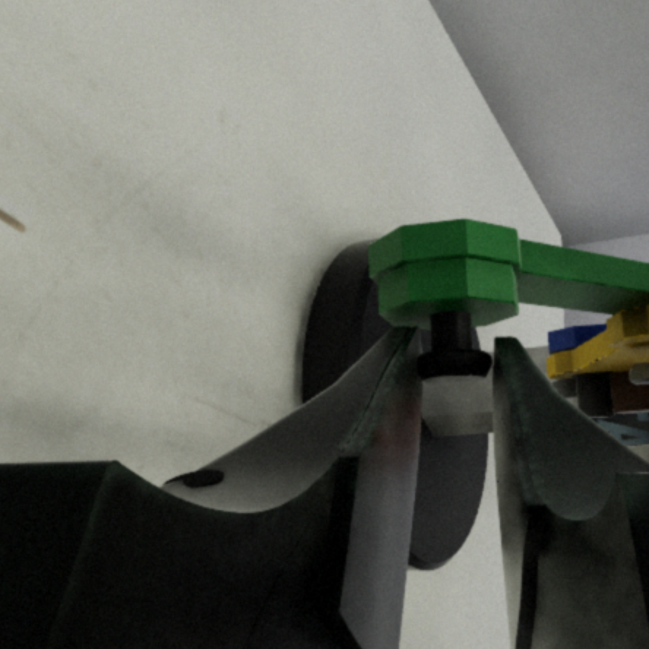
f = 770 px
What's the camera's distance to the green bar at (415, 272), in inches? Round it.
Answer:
5 inches
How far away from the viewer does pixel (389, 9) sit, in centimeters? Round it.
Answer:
53 centimeters
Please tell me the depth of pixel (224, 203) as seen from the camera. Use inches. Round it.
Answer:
14 inches
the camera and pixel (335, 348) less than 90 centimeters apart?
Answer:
Yes
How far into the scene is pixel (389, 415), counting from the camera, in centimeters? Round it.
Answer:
11 centimeters
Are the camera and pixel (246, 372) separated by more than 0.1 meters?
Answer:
Yes
